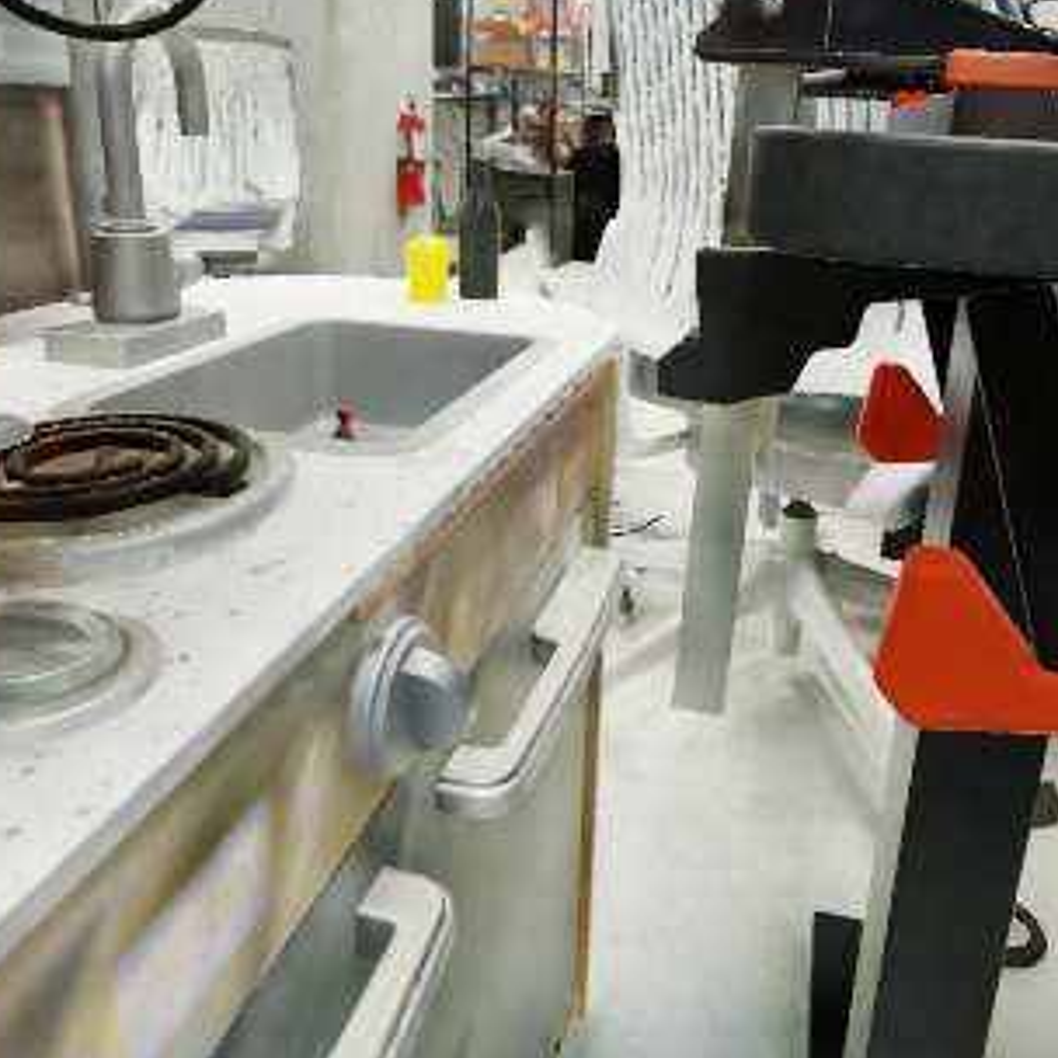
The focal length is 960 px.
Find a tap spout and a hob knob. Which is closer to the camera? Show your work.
Tap spout: at (116, 99), depth ≈ 51.4 cm
Hob knob: at (19, 638), depth ≈ 23.0 cm
Comparison: 23.0 < 51.4
Closer to the camera: hob knob
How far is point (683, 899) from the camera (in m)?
0.91
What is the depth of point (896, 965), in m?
0.46
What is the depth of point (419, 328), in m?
0.64
